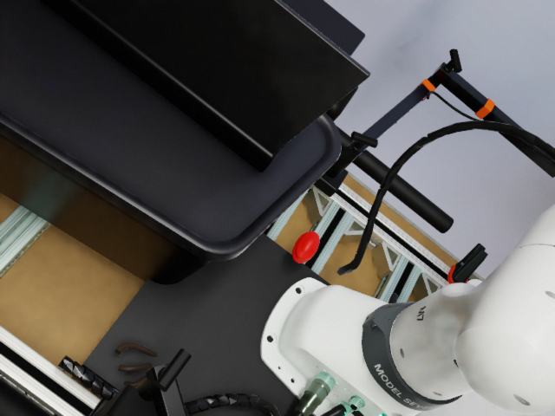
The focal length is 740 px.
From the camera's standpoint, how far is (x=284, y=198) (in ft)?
2.627

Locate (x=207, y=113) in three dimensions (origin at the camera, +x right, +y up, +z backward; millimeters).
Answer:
(-73, 99, -776)

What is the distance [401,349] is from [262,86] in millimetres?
315

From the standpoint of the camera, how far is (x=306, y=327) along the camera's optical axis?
34.32 inches

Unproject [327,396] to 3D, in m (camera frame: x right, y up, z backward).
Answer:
(0.060, -0.226, -0.893)

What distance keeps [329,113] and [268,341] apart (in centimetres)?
29.7

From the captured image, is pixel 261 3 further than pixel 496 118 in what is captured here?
No

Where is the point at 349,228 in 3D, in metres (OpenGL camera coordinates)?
(0.103, -0.029, -1.066)

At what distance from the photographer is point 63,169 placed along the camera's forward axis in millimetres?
715

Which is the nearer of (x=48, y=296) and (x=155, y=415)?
(x=155, y=415)

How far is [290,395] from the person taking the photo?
0.887 meters

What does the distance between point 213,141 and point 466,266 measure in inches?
18.82

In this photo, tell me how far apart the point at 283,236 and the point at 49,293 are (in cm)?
33.4

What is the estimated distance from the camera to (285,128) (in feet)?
2.463

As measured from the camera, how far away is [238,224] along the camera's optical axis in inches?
30.19

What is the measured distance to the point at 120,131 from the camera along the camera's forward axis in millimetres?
756

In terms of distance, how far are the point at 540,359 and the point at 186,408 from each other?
400mm

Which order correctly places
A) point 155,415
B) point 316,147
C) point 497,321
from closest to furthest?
1. point 497,321
2. point 155,415
3. point 316,147

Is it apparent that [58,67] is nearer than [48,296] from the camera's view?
Yes

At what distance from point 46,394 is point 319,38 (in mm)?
468

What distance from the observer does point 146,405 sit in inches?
26.21

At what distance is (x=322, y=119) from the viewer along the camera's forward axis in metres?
0.875

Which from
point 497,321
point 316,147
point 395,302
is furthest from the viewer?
point 395,302
